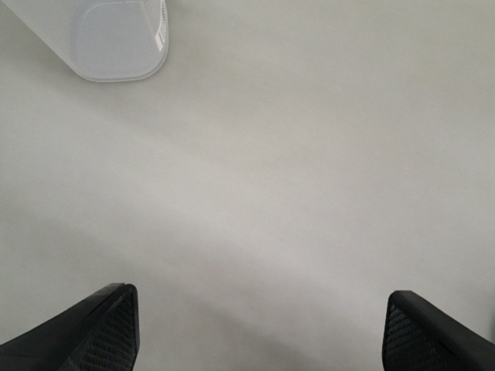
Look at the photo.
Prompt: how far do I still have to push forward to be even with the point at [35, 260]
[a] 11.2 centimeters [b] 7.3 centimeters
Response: a

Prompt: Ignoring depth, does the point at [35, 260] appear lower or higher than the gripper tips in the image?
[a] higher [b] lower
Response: a

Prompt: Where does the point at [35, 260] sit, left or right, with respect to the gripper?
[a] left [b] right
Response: a

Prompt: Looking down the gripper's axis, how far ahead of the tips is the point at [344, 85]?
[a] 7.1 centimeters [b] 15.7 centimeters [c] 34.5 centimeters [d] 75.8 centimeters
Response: b

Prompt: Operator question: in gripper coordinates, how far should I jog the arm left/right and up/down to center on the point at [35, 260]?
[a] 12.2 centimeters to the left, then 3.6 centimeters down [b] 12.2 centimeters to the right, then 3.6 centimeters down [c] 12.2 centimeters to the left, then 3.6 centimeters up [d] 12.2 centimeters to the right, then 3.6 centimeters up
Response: a

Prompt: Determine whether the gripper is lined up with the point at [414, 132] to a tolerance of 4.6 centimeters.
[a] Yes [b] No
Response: b

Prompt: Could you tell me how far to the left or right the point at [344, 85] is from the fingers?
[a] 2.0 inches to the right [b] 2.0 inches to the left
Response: a

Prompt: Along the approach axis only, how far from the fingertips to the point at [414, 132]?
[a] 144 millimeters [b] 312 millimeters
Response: a

